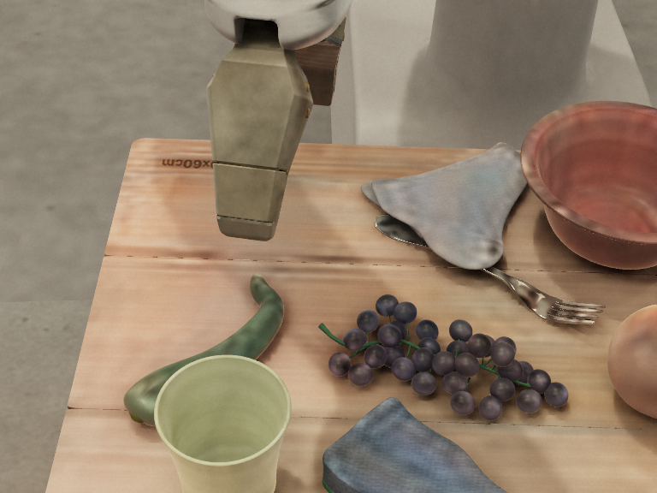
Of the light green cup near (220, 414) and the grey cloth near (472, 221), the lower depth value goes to the light green cup.
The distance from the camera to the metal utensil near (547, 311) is 30.7 inches.
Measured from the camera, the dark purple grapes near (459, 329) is 29.0 inches away.
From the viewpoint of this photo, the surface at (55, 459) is 27.0 inches away.
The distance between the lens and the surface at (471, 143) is 45.5 inches.
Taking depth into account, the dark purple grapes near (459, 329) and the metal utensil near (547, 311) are 3.3 inches apart.
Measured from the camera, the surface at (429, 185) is 34.1 inches away.
